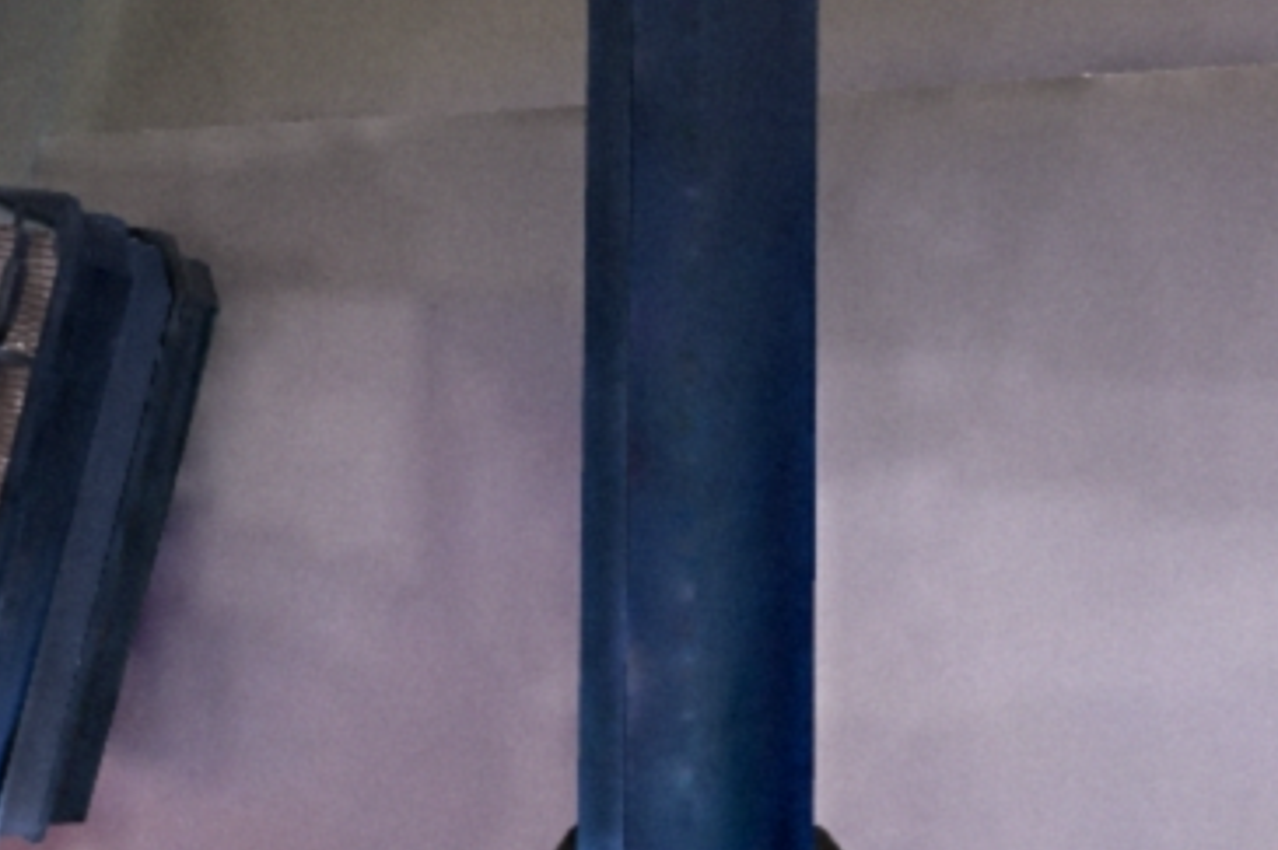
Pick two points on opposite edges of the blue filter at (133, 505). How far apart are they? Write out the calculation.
Real size ≈ 19.6 cm
Endpoints: (81, 821), (177, 245)
Size in the image = √((177 − 81)² + (821 − 245)²) = 584 px
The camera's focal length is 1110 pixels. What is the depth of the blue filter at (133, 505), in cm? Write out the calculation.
Depth = focal length × real size ÷ size in the image = 1110 × 19.6 ÷ 584 = 37.3 cm
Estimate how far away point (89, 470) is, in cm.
34.8
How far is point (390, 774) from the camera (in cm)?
29.4
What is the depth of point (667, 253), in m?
0.093
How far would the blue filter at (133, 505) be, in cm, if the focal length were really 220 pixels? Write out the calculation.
Depth = focal length × real size ÷ size in the image = 220 × 19.6 ÷ 584 = 7.4 cm
